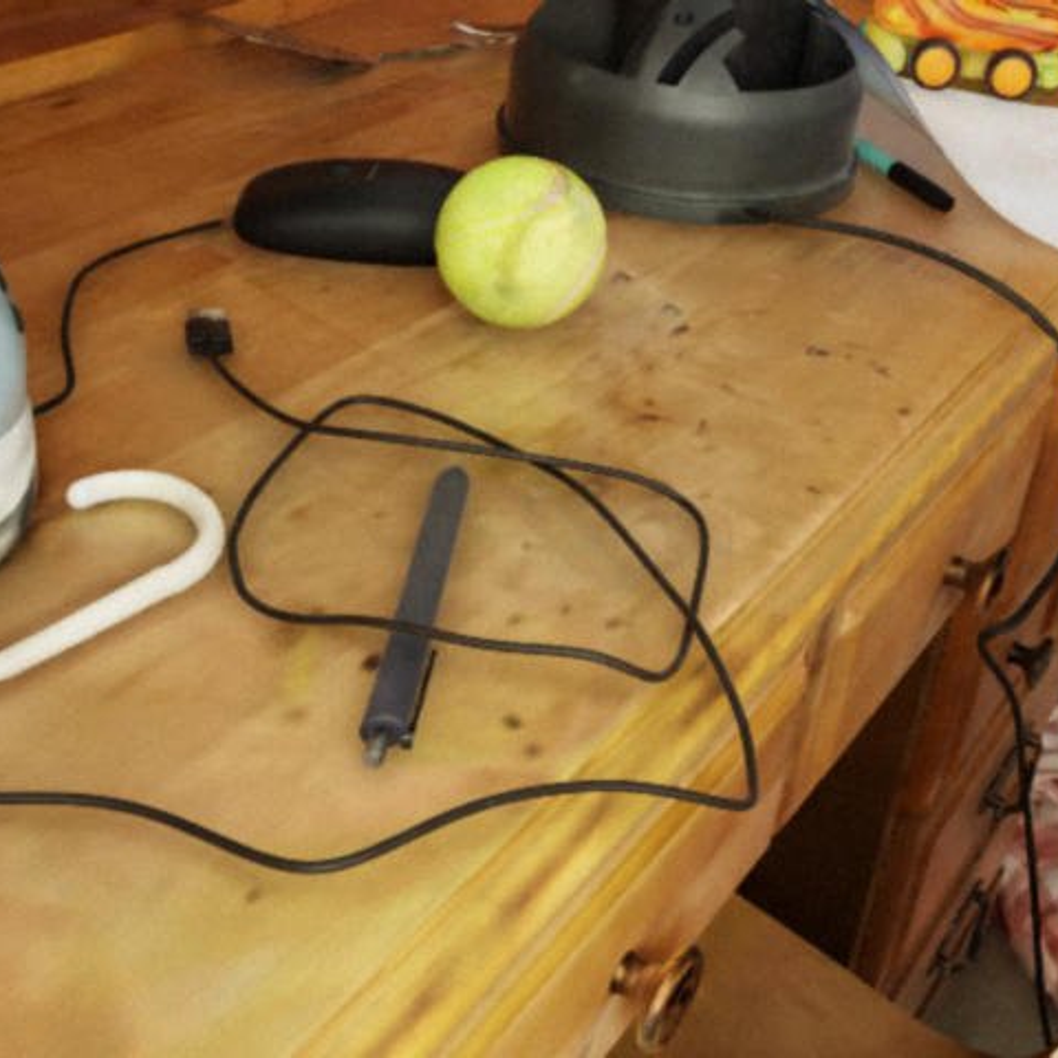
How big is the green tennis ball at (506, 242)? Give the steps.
True size ≈ 6.2 cm
Endpoints: (434, 242), (606, 242)
Size in pixels = 606 - 434 = 172 px
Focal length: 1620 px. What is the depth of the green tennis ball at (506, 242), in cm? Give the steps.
Depth = focal length * true size / size in pixels = 1620 * 6.2 / 172 = 58.4 cm
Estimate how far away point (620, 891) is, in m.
0.444
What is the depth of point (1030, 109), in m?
0.896
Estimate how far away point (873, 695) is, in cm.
63.1
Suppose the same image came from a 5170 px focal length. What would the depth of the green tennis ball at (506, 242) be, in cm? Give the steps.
Depth = focal length * true size / size in pixels = 5170 * 6.2 / 172 = 186.4 cm
